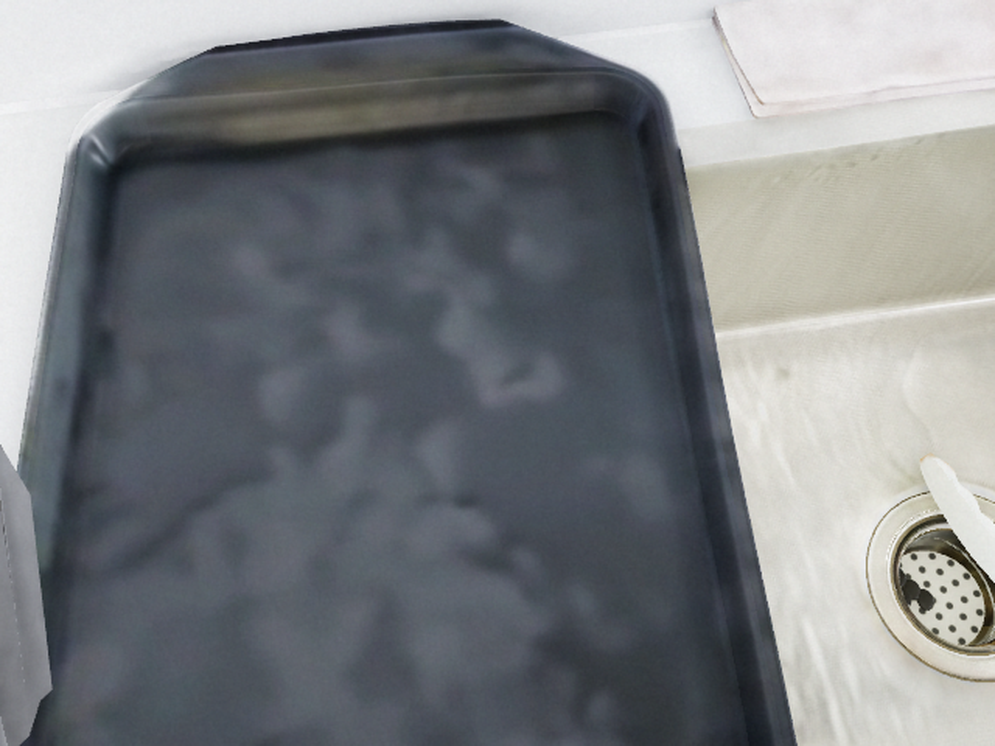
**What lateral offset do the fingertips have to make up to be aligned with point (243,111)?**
Left: 127 mm

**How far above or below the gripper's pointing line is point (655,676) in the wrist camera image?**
Down: 192 mm

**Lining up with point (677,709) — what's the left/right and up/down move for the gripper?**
Right: 61 mm, down: 199 mm

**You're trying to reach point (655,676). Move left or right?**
Right

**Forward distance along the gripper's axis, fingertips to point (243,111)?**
414 mm

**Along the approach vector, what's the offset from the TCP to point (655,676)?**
222 mm

